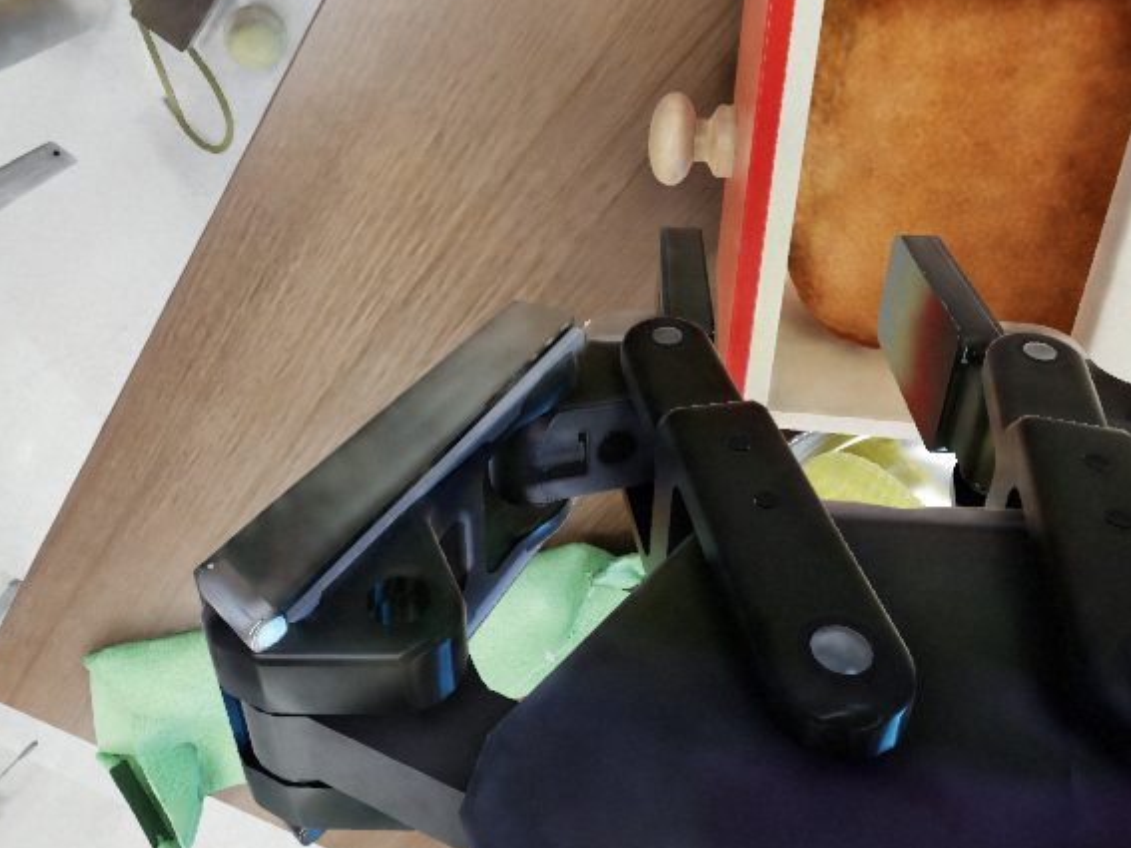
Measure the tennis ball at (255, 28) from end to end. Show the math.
Actual size: about 6.3 cm
Edge pixels: (255, 6), (255, 69)
Size in pixels = 69 - 6 = 63 px
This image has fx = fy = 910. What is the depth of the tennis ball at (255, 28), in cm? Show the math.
Depth = focal length * actual size / size in pixels = 910 * 6.3 / 63 = 91.0 cm
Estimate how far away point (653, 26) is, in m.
0.268
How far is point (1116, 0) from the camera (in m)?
0.190
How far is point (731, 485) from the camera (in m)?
0.090
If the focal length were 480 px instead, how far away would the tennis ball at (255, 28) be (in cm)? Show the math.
Depth = focal length * actual size / size in pixels = 480 * 6.3 / 63 = 48.0 cm
